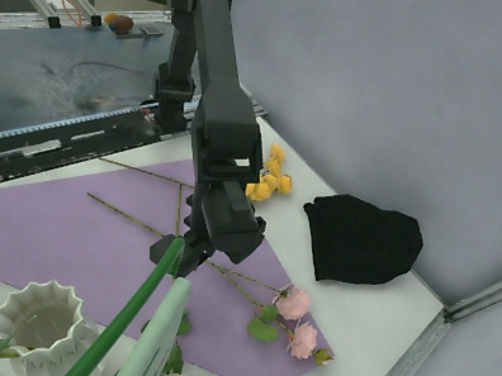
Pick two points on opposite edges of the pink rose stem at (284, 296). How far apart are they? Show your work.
True span: about 9.3 cm
Endpoints: (261, 317), (297, 285)
Span in the image = sqrt((297 - 261)^2 + (317 - 285)^2) = 48 px
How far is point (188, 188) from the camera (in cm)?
72.5
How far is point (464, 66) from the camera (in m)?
0.565
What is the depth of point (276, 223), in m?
0.741
